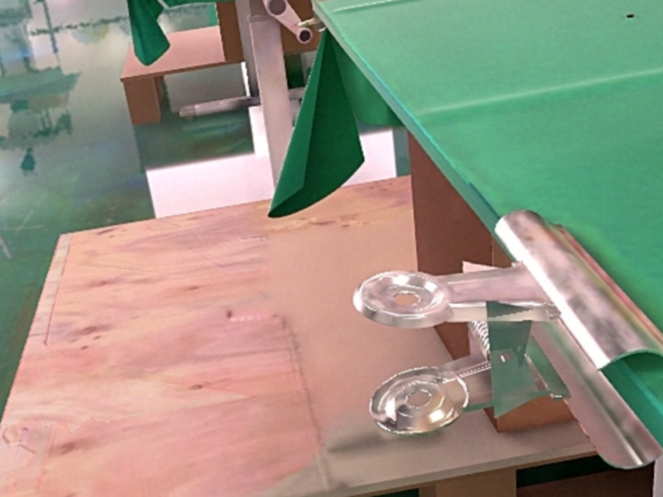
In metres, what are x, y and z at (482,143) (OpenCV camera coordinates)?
(0.057, -0.040, 0.315)

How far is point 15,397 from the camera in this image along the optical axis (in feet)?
3.537

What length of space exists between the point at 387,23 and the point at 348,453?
54.6 centimetres

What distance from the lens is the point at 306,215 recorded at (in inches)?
58.85

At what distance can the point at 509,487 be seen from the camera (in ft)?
3.062

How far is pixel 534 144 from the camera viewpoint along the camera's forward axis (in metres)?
0.307

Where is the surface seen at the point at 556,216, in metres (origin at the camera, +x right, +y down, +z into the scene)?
(0.067, -0.010, 0.253)

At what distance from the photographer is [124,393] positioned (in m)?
1.062

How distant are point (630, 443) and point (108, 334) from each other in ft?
3.538

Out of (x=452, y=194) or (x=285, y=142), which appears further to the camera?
(x=285, y=142)

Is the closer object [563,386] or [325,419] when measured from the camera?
[563,386]

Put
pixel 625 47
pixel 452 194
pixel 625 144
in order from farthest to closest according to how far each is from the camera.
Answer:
pixel 452 194, pixel 625 47, pixel 625 144

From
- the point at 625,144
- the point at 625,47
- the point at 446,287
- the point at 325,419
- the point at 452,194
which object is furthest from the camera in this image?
the point at 325,419

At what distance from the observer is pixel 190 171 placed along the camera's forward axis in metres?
2.245

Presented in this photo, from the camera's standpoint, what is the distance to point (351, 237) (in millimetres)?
1398

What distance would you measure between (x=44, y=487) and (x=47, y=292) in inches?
19.03

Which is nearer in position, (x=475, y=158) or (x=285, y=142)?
(x=475, y=158)

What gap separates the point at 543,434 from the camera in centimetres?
92.2

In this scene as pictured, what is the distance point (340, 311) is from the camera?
1.188m

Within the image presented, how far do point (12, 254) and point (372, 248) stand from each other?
0.977m

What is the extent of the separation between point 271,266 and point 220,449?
1.434 feet

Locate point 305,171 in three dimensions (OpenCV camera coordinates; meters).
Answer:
(-0.024, -0.070, 0.735)

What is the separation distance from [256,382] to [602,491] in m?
0.444
